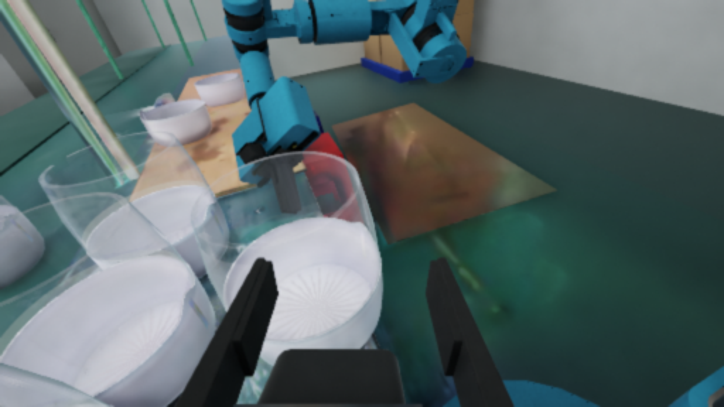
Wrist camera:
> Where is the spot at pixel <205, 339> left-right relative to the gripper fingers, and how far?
15.7 cm to the left
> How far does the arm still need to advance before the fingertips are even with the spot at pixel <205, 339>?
approximately 8.9 cm
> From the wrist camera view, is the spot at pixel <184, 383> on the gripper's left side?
yep
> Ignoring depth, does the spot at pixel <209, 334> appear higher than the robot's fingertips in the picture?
nope
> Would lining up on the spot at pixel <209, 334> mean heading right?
nope
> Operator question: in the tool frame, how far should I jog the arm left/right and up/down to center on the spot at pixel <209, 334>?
15.8 cm to the left, 18.1 cm down
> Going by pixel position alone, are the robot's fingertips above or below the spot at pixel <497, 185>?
below
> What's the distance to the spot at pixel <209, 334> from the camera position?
approximately 31.8 cm
